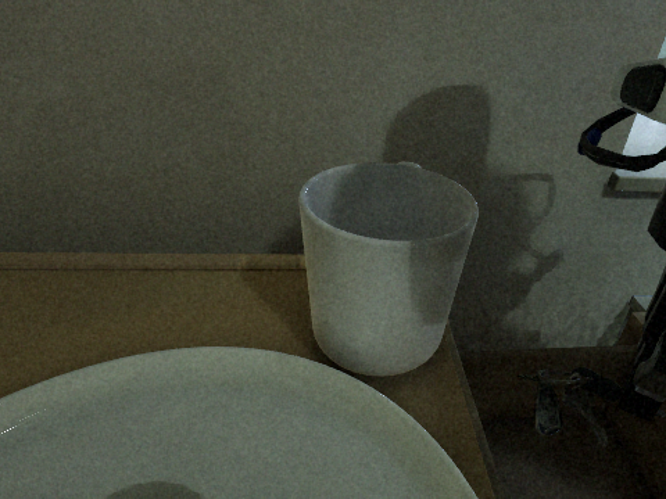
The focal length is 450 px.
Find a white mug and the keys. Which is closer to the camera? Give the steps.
White mug: at (400, 293), depth ≈ 21.1 cm
Keys: at (580, 401), depth ≈ 30.8 cm
Compare the depths: 21.1 < 30.8
Closer: white mug
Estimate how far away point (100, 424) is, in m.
0.21
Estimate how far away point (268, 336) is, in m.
0.28
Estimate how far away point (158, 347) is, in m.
0.26
